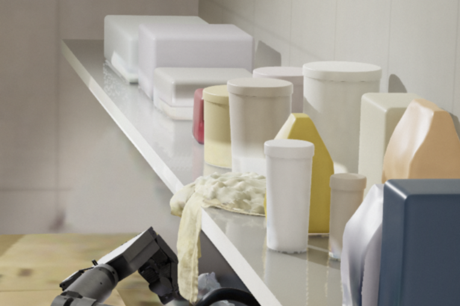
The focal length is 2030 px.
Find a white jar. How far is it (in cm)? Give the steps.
Location: (280, 157)
Opposite edges: (289, 139), (289, 251)
Apparent span = 251 − 139 = 112 px
Real span ≈ 13.7 cm
Distance = focal length × real span / apparent span = 2030 × 13.7 / 112 = 248.3 cm
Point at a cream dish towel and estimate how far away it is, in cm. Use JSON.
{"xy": [249, 199], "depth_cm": 272.5}
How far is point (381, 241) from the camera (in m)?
2.103
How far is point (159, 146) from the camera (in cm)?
317.5
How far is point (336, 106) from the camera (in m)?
2.855
